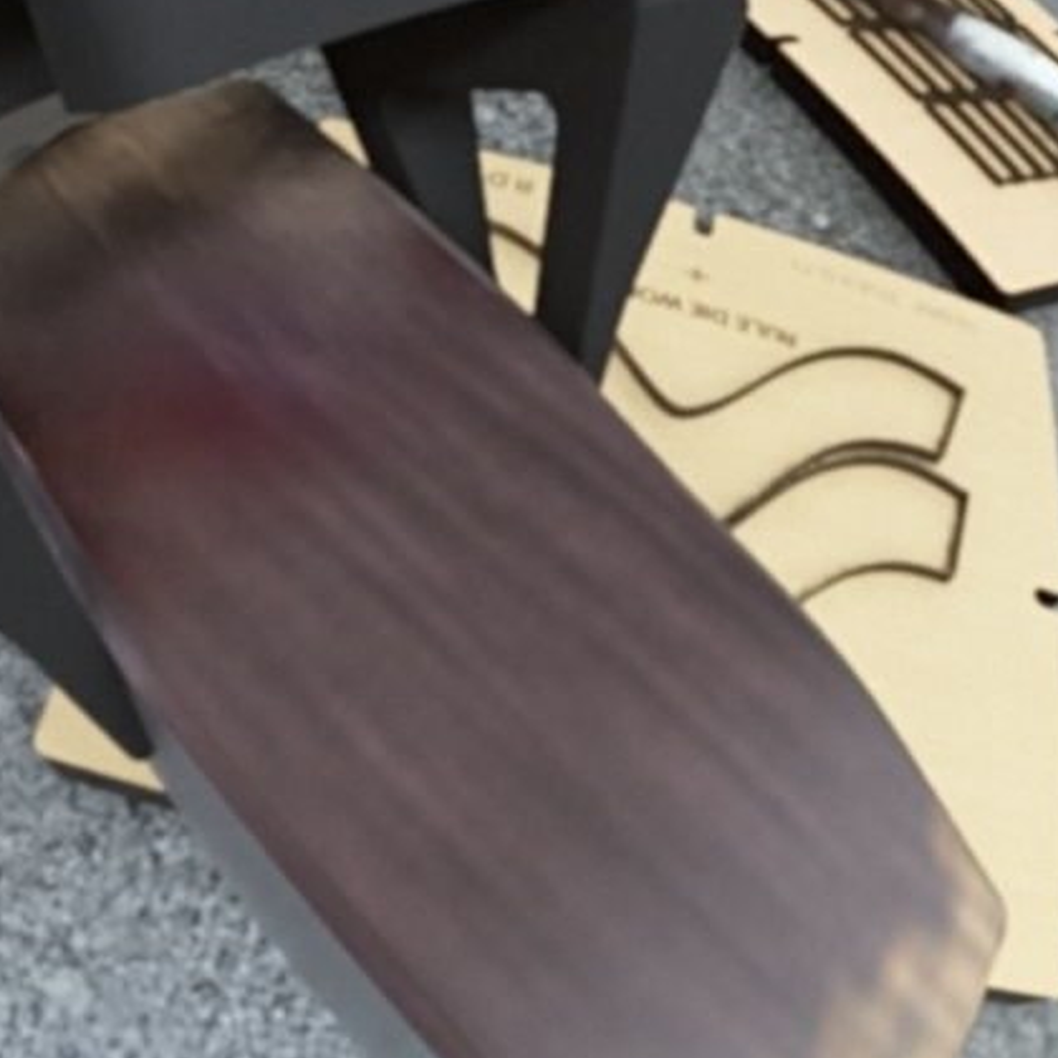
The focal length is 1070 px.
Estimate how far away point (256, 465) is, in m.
0.115
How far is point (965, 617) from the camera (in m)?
0.279
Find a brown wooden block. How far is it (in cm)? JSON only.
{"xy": [549, 748], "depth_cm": 10.6}
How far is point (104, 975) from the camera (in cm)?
23.2
